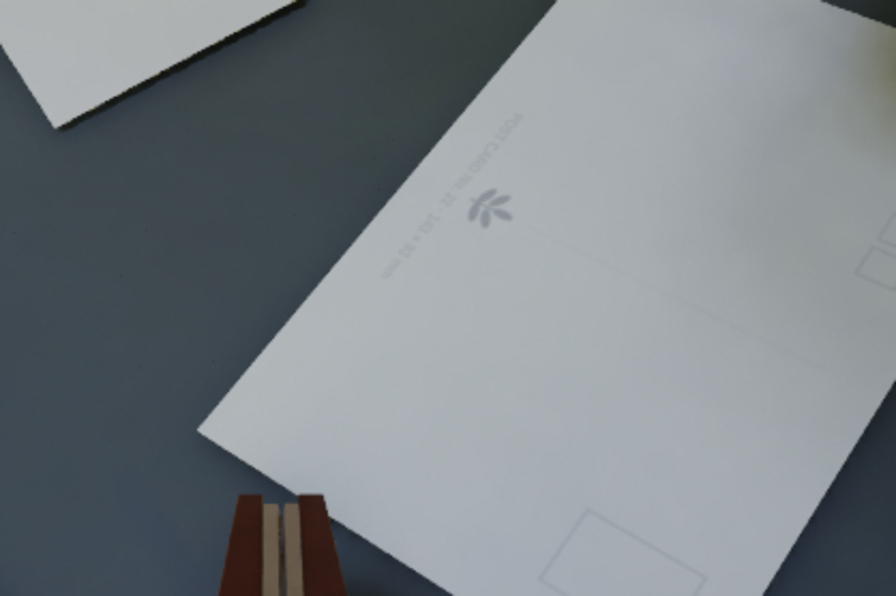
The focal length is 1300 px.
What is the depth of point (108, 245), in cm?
25.3
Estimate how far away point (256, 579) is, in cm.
15.6
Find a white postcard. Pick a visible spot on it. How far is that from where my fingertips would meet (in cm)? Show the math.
Where the fingertips would meet: at (280, 572), depth ≈ 18.3 cm
White postcard: at (590, 299), depth ≈ 22.7 cm
Forward = object depth − fingertip depth = 22.7 − 18.3 = 4.4 cm
Right of the fingertips ≈ 5.5 cm
Down from the fingertips ≈ -4.2 cm
Straight-line distance = √(forward² + right² + down²) = √(4.4² + 5.5² + (-4.2)²) = 8.2 cm
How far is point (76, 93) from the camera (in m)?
0.273
